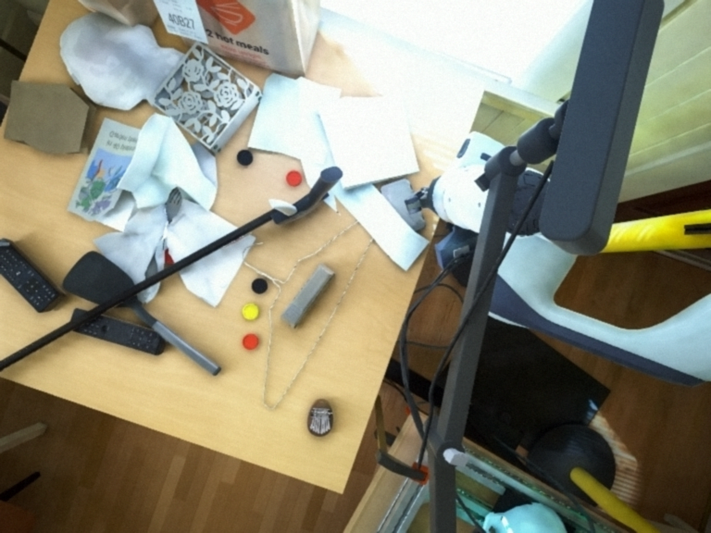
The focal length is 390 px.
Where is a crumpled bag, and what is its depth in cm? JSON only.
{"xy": [118, 55], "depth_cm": 72.4}
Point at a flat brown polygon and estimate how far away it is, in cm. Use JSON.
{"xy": [42, 124], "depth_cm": 76.0}
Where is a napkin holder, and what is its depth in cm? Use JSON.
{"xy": [191, 68], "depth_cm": 75.8}
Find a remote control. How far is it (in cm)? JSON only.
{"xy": [25, 266], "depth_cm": 74.9}
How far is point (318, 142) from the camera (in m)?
0.79
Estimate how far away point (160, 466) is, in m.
1.50
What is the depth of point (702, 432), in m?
1.57
